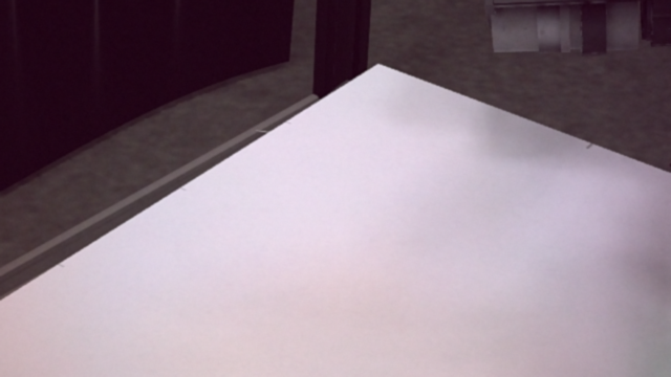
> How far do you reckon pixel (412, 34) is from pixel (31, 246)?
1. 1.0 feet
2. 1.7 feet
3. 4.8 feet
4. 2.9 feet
4. 2.9 feet
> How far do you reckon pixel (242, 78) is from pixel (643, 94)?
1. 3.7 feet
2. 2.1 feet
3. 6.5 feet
2. 2.1 feet
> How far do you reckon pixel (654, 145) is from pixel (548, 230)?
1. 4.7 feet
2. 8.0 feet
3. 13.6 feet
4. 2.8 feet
1. 4.7 feet
